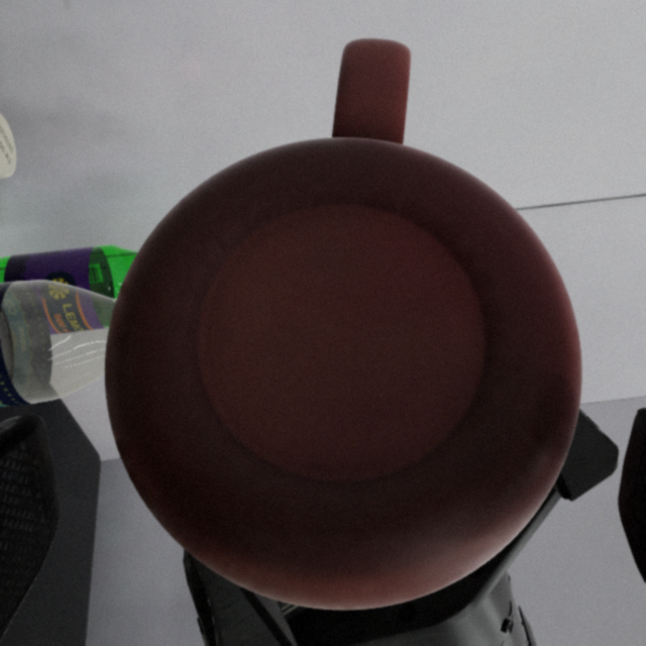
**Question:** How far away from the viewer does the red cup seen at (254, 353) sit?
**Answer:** 12.0 cm

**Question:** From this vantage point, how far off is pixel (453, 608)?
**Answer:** 21.5 cm

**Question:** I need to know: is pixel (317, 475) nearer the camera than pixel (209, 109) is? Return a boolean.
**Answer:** True

